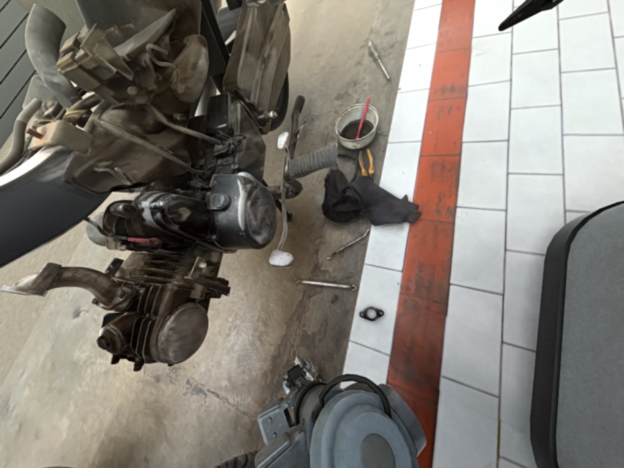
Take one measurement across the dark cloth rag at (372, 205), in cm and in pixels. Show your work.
Real span: about 27.9 cm
Endpoints: (325, 189), (416, 220)
Span in the image = sqrt((416 - 325)^2 + (220 - 189)^2) = 96 px
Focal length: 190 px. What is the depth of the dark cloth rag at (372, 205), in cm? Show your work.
Distance = focal length * real span / span in the image = 190 * 27.9 / 96 = 55.2 cm
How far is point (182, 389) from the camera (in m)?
0.648
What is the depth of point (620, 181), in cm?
43.3
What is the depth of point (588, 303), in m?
0.292
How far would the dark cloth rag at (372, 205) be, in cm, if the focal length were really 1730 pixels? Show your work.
Distance = focal length * real span / span in the image = 1730 * 27.9 / 96 = 502.8 cm
